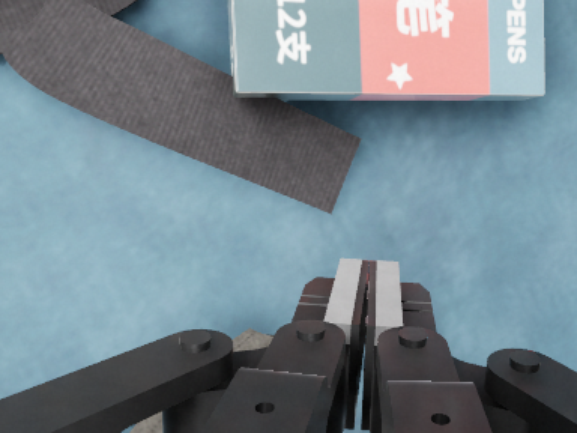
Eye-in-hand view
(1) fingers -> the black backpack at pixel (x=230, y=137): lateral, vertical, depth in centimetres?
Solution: 4.4 cm to the left / 2.9 cm up / 6.2 cm forward
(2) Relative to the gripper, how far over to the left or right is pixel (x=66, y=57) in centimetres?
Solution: 8.9 cm to the left
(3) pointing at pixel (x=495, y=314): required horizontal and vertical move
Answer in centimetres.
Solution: 4.2 cm to the right / 3.5 cm down
